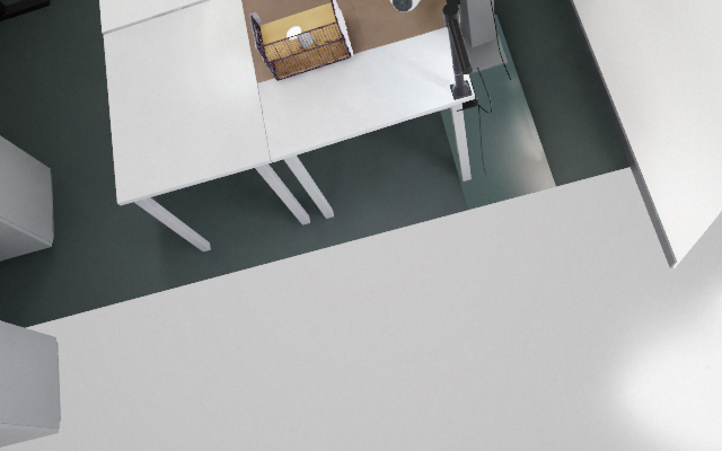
Input: Along the viewing direction, how far away is point (536, 1) (centimeters)? Round it.
Output: Roughly 340cm.
Input: How much distance separates the camera from point (459, 112) (centimeters)? Round it.
Output: Roughly 256cm.
Input: I want to know how far point (438, 214) is from the camera. Use centimeters. Round it.
Output: Roughly 313cm.
Input: Say how far point (438, 214) is from point (536, 1). Use centimeters. Round it.
Output: Roughly 122cm.
